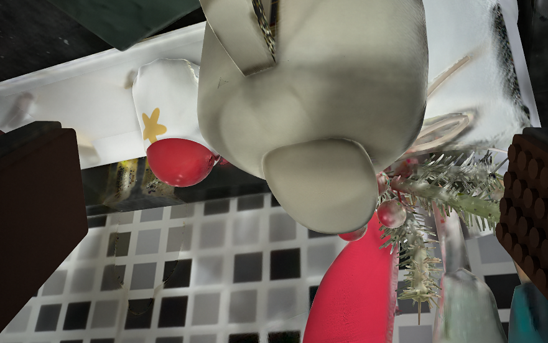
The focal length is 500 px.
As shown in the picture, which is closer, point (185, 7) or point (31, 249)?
point (31, 249)

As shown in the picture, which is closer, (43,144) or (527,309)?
(43,144)

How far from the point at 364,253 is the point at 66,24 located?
252mm

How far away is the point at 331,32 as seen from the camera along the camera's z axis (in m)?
0.112

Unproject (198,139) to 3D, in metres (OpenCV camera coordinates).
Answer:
(-0.052, -0.023, 0.350)

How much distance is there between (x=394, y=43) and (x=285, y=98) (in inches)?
1.12

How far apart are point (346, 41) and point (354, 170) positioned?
3.4 cm

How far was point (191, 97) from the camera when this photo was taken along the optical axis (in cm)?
35.3

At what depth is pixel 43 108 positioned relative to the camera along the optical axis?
1.402 feet

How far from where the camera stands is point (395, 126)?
0.408 ft

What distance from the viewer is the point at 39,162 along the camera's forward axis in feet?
0.246

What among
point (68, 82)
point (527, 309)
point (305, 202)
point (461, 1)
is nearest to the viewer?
point (305, 202)

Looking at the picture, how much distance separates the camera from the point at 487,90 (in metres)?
0.240

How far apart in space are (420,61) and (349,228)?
5.0cm

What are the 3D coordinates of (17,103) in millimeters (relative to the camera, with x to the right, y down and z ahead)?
(-214, -57, 422)

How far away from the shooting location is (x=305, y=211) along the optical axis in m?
0.142

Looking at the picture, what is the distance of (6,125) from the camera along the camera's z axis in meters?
0.435

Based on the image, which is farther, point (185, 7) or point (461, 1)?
point (185, 7)

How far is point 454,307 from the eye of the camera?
27.8 cm

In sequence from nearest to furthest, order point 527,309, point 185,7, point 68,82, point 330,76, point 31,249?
point 31,249 < point 330,76 < point 527,309 < point 185,7 < point 68,82

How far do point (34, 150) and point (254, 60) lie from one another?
52 mm

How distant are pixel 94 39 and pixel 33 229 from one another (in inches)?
12.43

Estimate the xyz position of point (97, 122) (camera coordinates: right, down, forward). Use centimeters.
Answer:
(-15.6, -4.3, 44.5)
